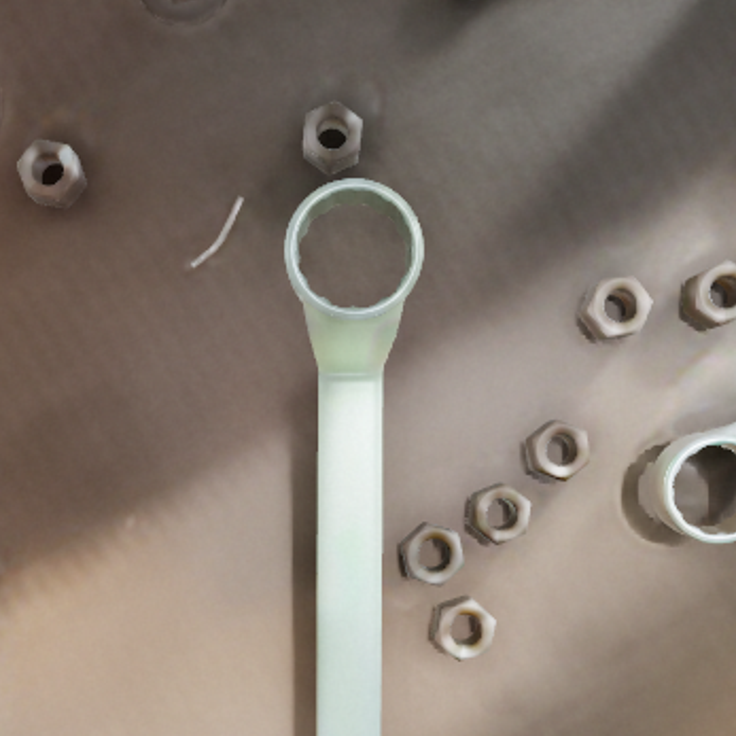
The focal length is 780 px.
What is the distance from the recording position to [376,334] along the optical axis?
15.0 cm

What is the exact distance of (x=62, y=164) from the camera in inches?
7.99

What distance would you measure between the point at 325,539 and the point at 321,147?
98 millimetres

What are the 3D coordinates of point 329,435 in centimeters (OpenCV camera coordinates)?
(-0.8, 1.5, 16.0)

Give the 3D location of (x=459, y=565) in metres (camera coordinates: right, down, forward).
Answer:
(0.023, 0.050, 0.191)

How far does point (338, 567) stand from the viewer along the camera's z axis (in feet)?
0.521

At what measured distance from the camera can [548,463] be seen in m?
0.195

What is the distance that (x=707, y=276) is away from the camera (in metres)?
0.203

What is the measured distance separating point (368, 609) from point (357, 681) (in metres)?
0.016

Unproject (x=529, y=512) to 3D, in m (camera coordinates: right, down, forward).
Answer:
(0.040, 0.037, 0.194)

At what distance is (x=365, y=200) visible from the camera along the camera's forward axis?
0.156 m

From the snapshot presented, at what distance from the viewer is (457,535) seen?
0.630ft

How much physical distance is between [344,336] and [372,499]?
0.115ft

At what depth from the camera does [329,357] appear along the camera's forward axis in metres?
0.155

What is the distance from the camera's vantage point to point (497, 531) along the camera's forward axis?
19.3cm
